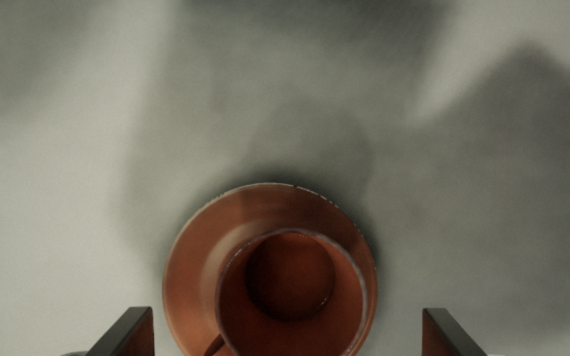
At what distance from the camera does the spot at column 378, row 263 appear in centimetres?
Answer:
22.8 centimetres
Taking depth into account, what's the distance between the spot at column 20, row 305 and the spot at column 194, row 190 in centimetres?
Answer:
10.3 centimetres
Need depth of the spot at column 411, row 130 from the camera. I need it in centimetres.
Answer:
22.5 centimetres
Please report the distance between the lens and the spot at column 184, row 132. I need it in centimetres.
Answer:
22.5 centimetres
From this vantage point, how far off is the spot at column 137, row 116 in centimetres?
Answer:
22.5 centimetres
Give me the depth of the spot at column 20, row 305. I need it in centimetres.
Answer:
22.9 centimetres
